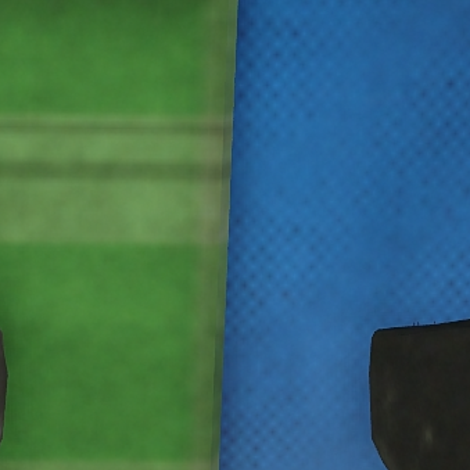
What's the planar correction from the current tool axis to the spot at pixel (119, 297) in m? Leave out the unit. Positive means right and down. Answer: -0.007, -0.006
Distance between end-effector fingertips and the spot at pixel (179, 273) in m? Leave out the unit. Answer: 0.010
What is the Euclidean distance from the gripper fingertips to the spot at pixel (47, 404) in m? Leave out the unit. Answer: 0.017
How far away along the pointing direction is the spot at pixel (119, 297) from the gripper fingertips in m? Leave out the unit. Answer: 0.005
